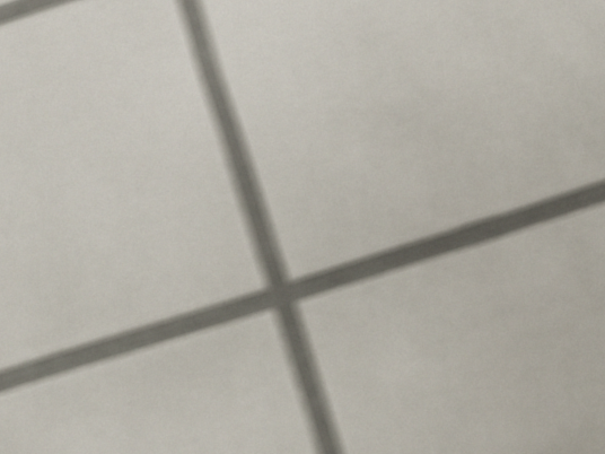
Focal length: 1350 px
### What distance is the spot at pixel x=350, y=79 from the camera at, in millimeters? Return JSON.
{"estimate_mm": 149}

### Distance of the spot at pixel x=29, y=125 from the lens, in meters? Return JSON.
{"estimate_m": 0.150}

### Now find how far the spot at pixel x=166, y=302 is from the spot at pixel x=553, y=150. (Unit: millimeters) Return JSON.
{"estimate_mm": 45}

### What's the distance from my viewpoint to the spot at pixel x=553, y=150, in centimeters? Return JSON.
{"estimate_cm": 14.5}

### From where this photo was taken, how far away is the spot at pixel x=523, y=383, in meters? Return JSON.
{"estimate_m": 0.142}

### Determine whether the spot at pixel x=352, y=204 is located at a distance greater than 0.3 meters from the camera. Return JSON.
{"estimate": false}

